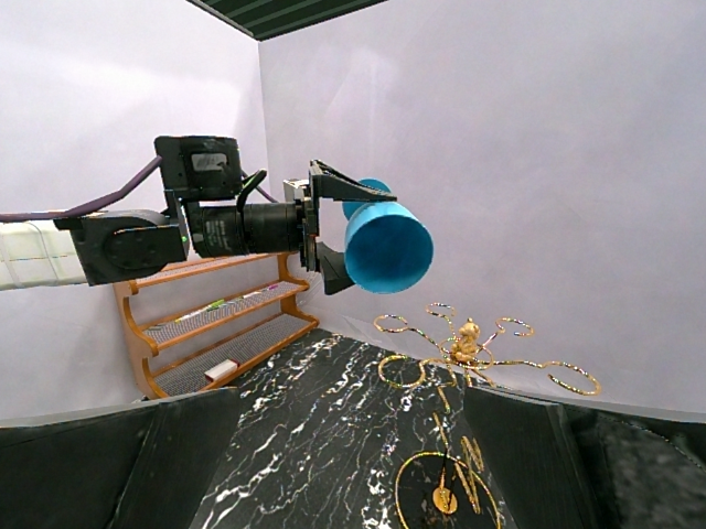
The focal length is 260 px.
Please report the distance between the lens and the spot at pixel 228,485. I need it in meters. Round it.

roughly 0.45 m

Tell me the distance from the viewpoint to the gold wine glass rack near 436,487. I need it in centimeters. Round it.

roughly 44 cm

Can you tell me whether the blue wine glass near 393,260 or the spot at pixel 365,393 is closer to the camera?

the blue wine glass near 393,260

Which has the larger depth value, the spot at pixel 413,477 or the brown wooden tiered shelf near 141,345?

the brown wooden tiered shelf near 141,345

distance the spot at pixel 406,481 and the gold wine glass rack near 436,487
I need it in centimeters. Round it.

roughly 5 cm

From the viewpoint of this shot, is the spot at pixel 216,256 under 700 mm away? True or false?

true

